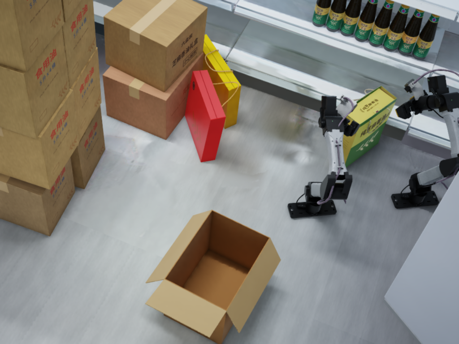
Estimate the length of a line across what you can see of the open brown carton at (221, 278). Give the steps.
Actual span ≈ 36.4 cm
Opposite edges: (169, 249), (258, 299)
Span in pixels = √((258 − 169)² + (299 − 249)²) = 102 px
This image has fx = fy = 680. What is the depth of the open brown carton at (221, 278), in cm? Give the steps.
Distance from the camera = focal length × actual span / span in pixels = 680 × 36.4 / 102 = 242.7 cm
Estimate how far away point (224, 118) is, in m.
2.77
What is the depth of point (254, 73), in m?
3.16
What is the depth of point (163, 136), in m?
2.99
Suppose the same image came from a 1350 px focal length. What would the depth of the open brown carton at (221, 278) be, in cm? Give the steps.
Distance from the camera = focal length × actual span / span in pixels = 1350 × 36.4 / 102 = 481.8 cm
